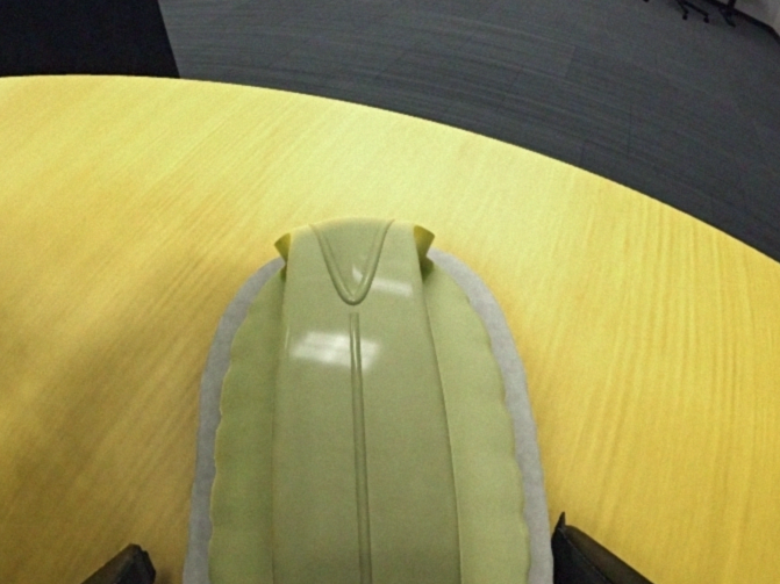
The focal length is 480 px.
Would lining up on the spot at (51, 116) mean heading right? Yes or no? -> No.
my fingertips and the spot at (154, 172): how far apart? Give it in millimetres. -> 183 millimetres.
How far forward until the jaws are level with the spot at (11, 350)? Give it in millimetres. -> 68 millimetres.
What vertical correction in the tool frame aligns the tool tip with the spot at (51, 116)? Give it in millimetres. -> Up by 113 millimetres.
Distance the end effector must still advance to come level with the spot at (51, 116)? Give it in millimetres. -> 228 millimetres.
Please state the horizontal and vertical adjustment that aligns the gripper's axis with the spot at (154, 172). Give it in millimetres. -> Left by 86 millimetres / up by 70 millimetres.
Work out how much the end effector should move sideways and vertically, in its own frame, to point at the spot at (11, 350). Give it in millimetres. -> Left by 125 millimetres / up by 20 millimetres.
